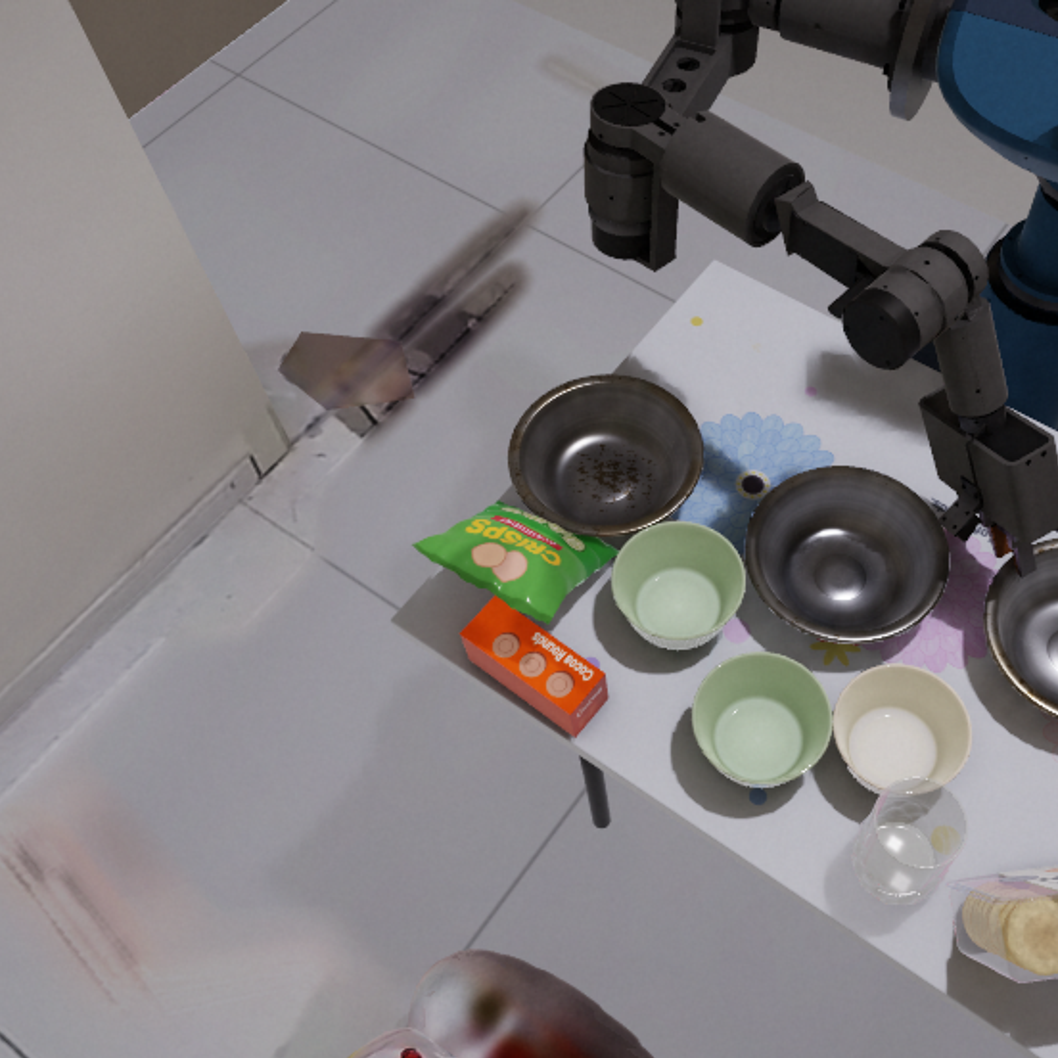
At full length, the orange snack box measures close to 13.6 cm.
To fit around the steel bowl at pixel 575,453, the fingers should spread 18.7 cm.
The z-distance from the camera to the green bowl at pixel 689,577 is 108.6 cm.
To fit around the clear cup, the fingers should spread 6.9 cm.
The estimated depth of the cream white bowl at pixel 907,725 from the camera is 101.2 cm.
